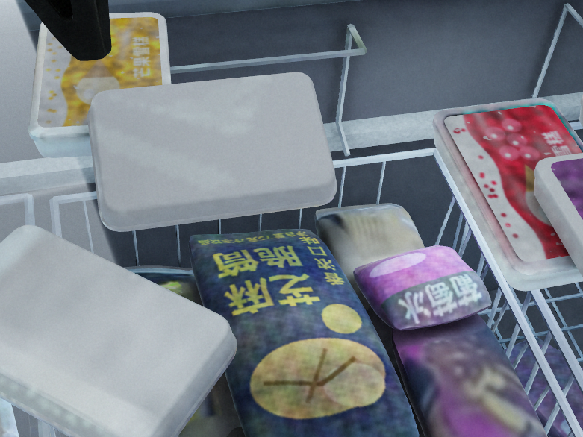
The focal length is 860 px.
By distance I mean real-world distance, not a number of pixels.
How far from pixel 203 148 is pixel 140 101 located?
0.109 feet

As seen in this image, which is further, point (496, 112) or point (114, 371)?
point (496, 112)

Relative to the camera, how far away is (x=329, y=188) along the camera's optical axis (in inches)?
13.82

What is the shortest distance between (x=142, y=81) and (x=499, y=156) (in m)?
0.16

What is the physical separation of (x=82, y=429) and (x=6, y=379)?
31 mm

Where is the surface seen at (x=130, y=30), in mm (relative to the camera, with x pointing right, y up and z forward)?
(-78, 91, 420)

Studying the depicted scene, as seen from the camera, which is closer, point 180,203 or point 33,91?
point 180,203

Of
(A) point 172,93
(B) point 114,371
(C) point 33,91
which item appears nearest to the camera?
(B) point 114,371

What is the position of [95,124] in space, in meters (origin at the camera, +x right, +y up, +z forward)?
(-0.079, 0.038, 0.347)

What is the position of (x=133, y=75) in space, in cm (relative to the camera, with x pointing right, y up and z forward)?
(-7.2, 6.5, 39.3)

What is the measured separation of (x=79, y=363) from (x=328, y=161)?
5.11 inches

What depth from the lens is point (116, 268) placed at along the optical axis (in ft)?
1.02

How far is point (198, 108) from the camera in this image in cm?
35.5

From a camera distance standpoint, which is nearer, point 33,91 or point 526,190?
point 526,190

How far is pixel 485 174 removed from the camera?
1.165ft

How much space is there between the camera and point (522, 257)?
12.80 inches

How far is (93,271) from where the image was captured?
31.0 cm

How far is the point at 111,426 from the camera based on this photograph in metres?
0.27

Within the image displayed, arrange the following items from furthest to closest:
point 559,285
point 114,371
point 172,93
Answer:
1. point 172,93
2. point 559,285
3. point 114,371

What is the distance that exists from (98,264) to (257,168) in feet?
0.25

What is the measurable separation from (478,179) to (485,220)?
0.02 m

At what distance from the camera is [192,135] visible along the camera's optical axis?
34.9 centimetres

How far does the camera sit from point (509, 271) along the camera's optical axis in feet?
1.08
